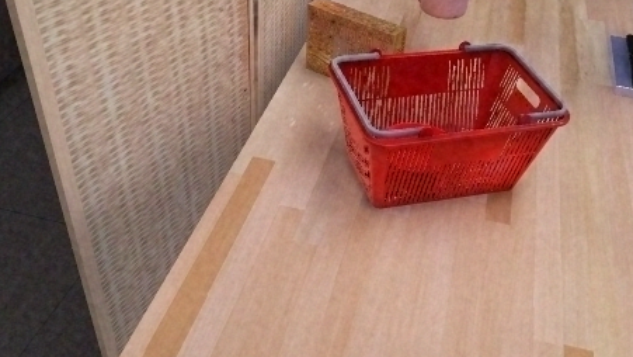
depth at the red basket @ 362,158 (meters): 0.9
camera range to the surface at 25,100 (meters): 2.4
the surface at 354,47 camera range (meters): 1.1
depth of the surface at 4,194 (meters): 2.1
